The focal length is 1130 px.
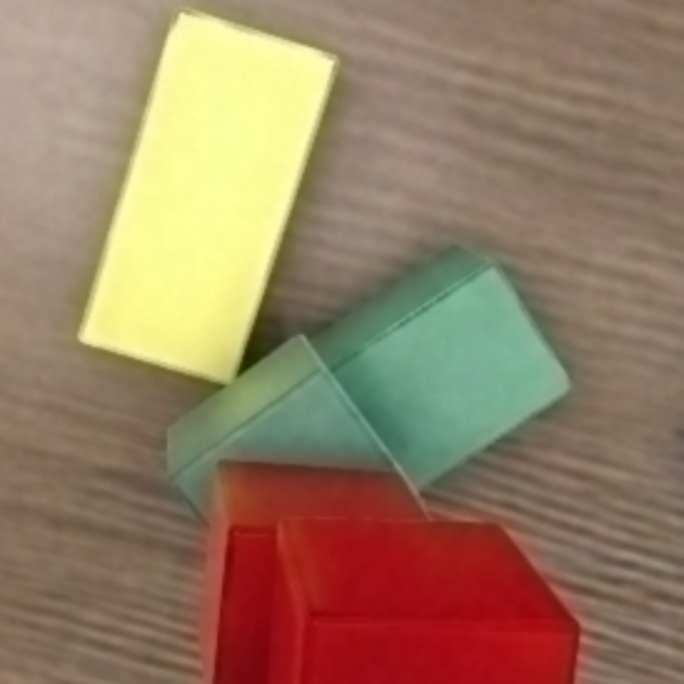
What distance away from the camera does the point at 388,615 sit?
11.8cm

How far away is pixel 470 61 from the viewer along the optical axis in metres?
0.225

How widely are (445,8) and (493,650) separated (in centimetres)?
14.1

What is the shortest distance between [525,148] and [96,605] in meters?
0.129

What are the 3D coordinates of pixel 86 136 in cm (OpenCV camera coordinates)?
(-5.0, -4.0, 21.7)

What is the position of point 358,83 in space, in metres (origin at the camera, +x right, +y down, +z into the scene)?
(0.003, -0.050, 0.223)

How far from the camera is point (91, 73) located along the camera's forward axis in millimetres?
215

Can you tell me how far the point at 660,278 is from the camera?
23.9 centimetres

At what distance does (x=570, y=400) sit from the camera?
24.2 centimetres

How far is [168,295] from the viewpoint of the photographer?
19.7 centimetres

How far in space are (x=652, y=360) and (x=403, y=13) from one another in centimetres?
8.7

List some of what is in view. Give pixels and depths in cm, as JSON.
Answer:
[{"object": "small green block", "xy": [290, 420], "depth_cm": 17.2}]

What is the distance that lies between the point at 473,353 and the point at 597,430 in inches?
1.99

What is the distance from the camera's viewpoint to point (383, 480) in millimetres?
170

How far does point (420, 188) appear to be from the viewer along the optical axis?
22.9cm
